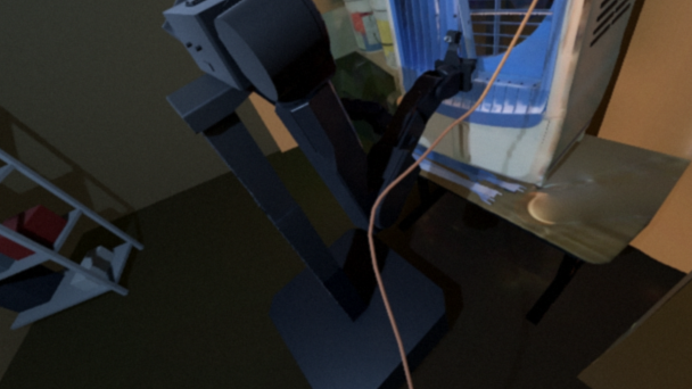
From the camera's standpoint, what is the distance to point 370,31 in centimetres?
160.8

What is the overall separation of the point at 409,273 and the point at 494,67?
83.5 centimetres

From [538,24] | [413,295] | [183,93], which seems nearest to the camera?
[183,93]

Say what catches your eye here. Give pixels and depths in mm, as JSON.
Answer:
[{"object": "louver strip", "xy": [463, 9], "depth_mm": 644}]

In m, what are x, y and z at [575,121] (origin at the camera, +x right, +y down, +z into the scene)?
(0.629, -0.201, 0.794)

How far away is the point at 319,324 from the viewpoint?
48.01 inches

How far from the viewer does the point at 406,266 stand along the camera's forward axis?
1270 millimetres

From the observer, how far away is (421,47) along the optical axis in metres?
0.863

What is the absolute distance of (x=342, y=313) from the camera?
1221 mm

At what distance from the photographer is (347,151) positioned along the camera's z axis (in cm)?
49.8

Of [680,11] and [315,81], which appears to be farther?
[680,11]

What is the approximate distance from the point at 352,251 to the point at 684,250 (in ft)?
4.220

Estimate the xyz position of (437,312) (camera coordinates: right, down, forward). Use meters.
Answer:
(0.347, 0.448, 1.108)

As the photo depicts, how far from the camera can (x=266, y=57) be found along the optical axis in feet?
1.143

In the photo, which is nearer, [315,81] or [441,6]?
[315,81]

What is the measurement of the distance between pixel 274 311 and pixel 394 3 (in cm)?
127.4

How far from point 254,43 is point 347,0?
147.7cm

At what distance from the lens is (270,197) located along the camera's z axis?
0.677 meters
